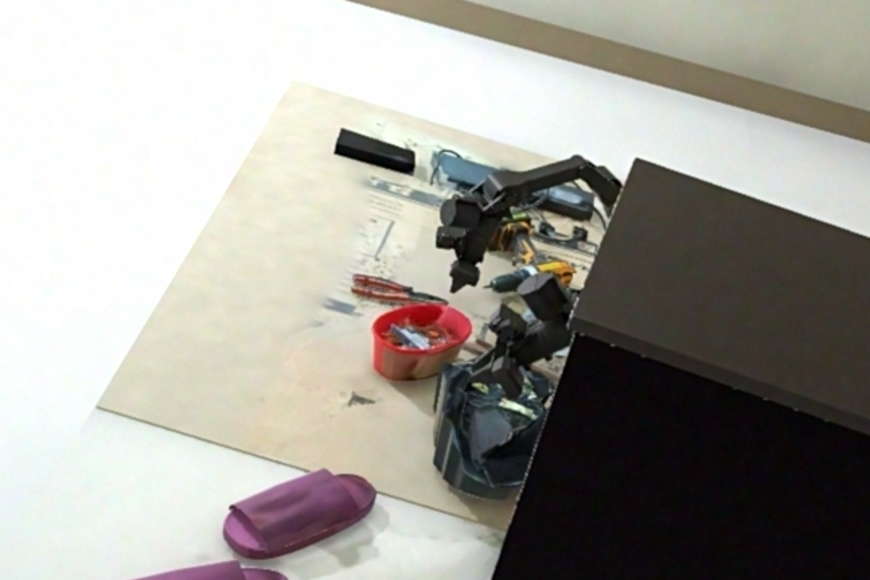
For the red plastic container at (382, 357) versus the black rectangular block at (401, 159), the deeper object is the black rectangular block.
